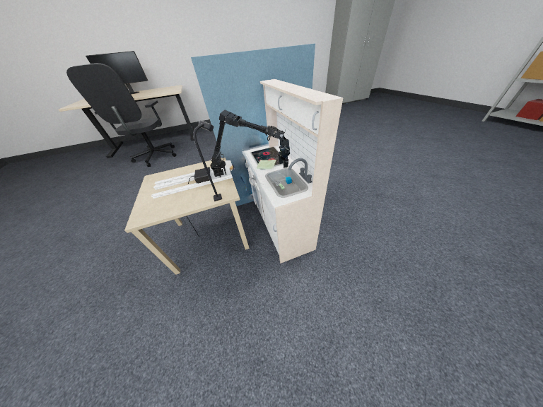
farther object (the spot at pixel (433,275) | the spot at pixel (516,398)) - the spot at pixel (433,275)
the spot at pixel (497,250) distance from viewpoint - 110.8 centimetres
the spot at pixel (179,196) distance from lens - 97.4 centimetres
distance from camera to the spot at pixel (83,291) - 112.9 centimetres
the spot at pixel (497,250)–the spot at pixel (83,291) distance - 276.0 centimetres
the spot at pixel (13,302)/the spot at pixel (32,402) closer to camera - the spot at pixel (32,402)
